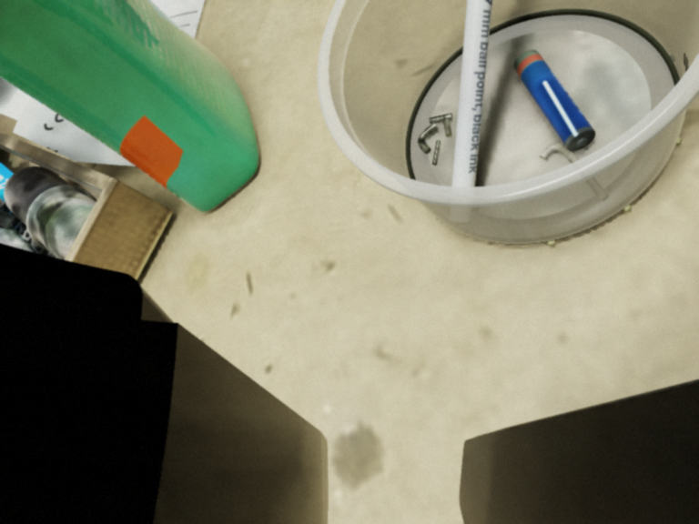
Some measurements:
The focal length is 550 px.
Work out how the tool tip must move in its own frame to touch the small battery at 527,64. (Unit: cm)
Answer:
You'd move 5.9 cm to the right, 5.3 cm up and 15.1 cm forward.
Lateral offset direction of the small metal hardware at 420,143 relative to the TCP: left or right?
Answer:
Right for the small metal hardware at 420,143.
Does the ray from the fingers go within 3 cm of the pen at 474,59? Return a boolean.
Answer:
false
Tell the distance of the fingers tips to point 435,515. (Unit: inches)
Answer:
4.4 in in a straight line.
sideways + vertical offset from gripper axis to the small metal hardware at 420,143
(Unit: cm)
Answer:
In the gripper's frame, pointing the fingers straight at the small metal hardware at 420,143 calls for a shift of 2.2 cm to the right and 2.3 cm up.
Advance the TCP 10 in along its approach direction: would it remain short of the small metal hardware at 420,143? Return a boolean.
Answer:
false
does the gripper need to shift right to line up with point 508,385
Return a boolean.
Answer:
true
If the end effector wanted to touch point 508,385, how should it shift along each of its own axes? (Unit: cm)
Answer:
In the end effector's frame, the offset from the fingertips to point 508,385 is 4.6 cm to the right, 4.5 cm down and 8.9 cm forward.
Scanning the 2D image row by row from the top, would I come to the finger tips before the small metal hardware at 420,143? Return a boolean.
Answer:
False.
